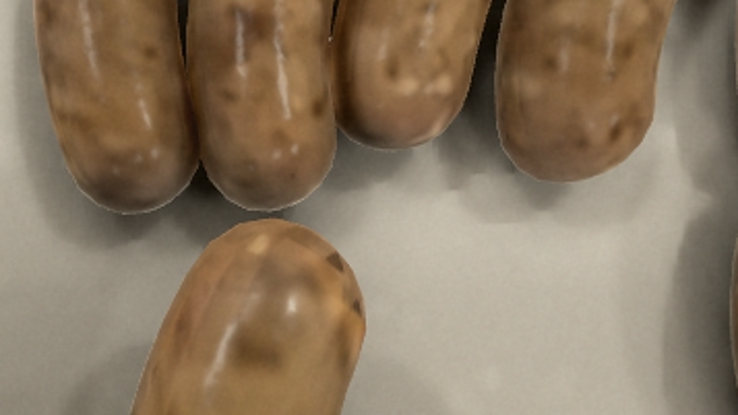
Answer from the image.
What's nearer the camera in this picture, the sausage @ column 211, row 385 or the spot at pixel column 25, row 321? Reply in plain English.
Looking at the sausage @ column 211, row 385 and the spot at pixel column 25, row 321, the camera sits closer to the sausage @ column 211, row 385.
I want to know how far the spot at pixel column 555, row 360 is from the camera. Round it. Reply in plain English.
The distance from the camera to the spot at pixel column 555, row 360 is 0.17m.
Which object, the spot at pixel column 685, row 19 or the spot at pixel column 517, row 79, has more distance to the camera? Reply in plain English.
As for the spot at pixel column 685, row 19 and the spot at pixel column 517, row 79, the farther away is the spot at pixel column 685, row 19.
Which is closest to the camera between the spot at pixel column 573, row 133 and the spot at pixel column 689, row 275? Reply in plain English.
Comparing how far the spot at pixel column 573, row 133 and the spot at pixel column 689, row 275 are from the camera, the nearer is the spot at pixel column 573, row 133.
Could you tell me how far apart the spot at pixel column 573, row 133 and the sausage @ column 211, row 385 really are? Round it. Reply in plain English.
The sausage @ column 211, row 385 lies at a distance from the spot at pixel column 573, row 133 of about 0.10m.
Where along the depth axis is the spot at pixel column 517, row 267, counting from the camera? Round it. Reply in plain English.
The estimated depth of the spot at pixel column 517, row 267 from the camera is 0.18m.
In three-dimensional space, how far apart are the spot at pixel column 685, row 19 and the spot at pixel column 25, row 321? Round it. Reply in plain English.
The segment joining the spot at pixel column 685, row 19 and the spot at pixel column 25, row 321 has a length of 0.18m.
